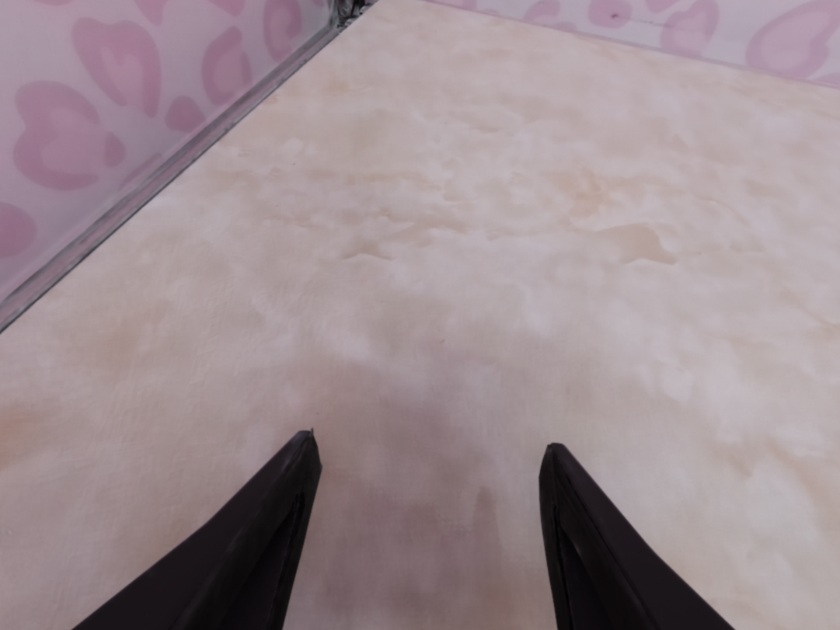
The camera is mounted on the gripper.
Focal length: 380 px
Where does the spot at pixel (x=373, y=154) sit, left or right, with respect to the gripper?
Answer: Left, I think.
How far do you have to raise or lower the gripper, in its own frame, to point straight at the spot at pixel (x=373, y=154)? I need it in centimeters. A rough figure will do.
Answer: It's 4 centimeters up in the gripper's frame.
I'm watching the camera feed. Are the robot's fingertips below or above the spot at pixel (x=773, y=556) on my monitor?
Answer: The robot's fingertips appear above the spot at pixel (x=773, y=556) in the camera image.
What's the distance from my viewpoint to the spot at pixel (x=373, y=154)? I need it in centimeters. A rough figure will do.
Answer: 24 centimeters, roughly.
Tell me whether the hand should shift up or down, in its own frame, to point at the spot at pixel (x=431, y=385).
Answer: Move the gripper down.
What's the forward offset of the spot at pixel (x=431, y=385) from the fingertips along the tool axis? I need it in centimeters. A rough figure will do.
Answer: It's 6 centimeters.
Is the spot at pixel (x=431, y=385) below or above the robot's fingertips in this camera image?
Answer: The spot at pixel (x=431, y=385) appears above the robot's fingertips in the camera image.
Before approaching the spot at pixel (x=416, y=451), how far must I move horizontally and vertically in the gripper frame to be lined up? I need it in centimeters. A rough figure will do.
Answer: It's 1 centimeter left and 4 centimeters down in the gripper's frame.
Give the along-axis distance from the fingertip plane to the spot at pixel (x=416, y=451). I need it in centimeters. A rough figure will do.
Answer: 3 centimeters in the pointing direction.
